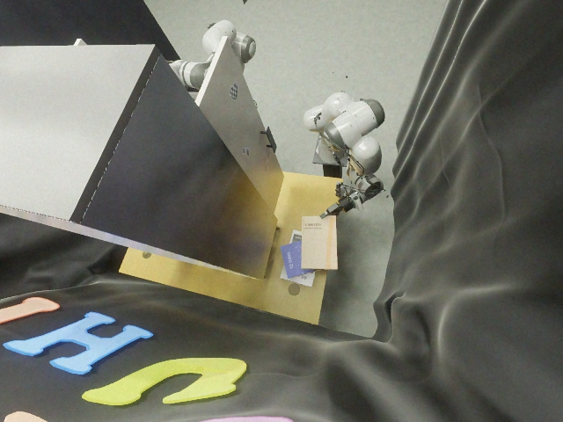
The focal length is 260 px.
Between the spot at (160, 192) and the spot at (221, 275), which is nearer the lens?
the spot at (160, 192)

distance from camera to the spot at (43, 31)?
126.7 centimeters

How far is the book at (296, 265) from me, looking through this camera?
128.7 centimeters

